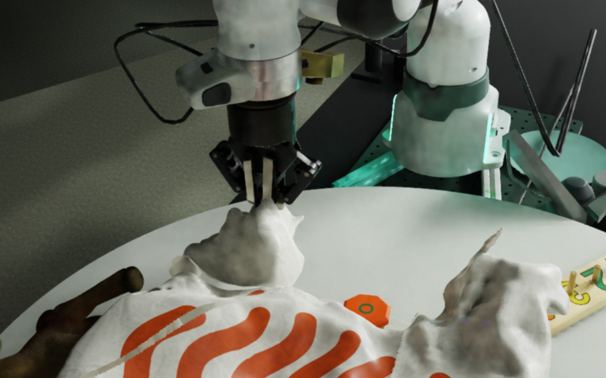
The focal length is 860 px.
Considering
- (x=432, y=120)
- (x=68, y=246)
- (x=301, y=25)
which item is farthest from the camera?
(x=68, y=246)

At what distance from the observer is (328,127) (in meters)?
1.52

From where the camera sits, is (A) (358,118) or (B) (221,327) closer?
(B) (221,327)

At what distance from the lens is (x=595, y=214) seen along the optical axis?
1153 millimetres

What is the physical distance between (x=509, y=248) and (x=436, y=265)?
3.90 inches

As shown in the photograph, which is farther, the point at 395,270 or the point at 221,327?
the point at 395,270

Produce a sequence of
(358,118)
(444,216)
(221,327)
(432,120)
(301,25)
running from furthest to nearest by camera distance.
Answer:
(358,118) > (432,120) > (444,216) > (301,25) > (221,327)

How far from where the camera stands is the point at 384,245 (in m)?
1.08

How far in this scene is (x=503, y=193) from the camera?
51.82 inches

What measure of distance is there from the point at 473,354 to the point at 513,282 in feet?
0.28

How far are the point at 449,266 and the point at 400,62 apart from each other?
671mm

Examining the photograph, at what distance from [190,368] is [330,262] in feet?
1.02

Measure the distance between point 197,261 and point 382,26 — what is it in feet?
1.08

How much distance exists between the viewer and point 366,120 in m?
1.53

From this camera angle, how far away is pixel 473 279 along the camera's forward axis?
2.840 ft

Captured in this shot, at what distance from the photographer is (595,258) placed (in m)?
1.05

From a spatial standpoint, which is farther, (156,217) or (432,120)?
(156,217)

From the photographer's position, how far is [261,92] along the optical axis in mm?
884

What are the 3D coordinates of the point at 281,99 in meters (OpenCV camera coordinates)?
(-0.023, -0.094, 0.909)

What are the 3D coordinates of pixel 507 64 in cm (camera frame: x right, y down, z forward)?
(40.2, -24.4, 170.1)

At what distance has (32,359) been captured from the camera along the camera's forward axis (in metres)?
0.86

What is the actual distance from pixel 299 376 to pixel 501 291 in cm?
21.3

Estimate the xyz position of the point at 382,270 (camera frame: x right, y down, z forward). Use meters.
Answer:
(0.096, 0.098, 1.045)
